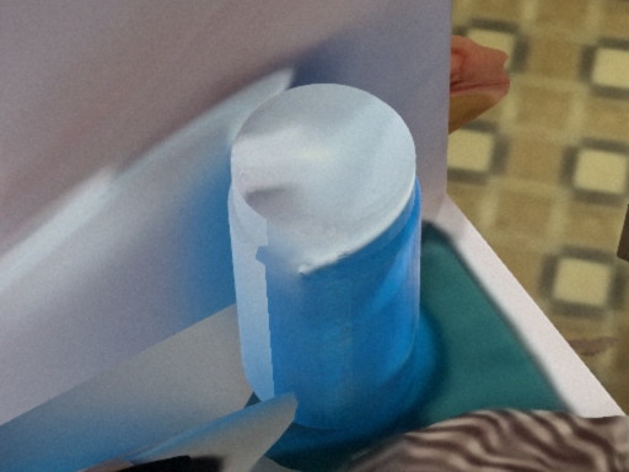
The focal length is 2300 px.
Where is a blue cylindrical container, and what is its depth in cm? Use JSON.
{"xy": [354, 320], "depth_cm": 107.2}
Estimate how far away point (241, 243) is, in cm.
105.6
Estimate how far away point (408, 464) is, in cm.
111.8
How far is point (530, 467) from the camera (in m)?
1.118
